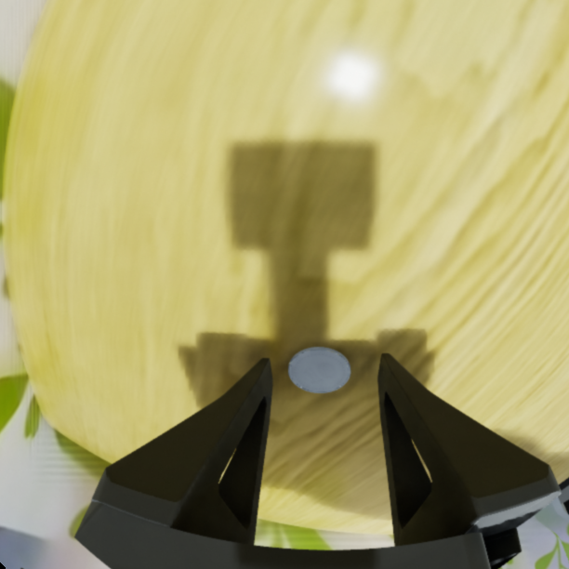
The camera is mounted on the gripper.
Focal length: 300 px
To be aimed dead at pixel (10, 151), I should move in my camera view up.
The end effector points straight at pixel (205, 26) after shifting 3.6 centimetres left and 12.1 centimetres up.
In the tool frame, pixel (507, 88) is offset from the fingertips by 5.9 centimetres right, 10.3 centimetres up and 0.8 centimetres forward.
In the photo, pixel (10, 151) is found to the left of the gripper.
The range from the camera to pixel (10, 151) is 7.5 centimetres.
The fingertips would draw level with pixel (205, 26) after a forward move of 0.8 centimetres.
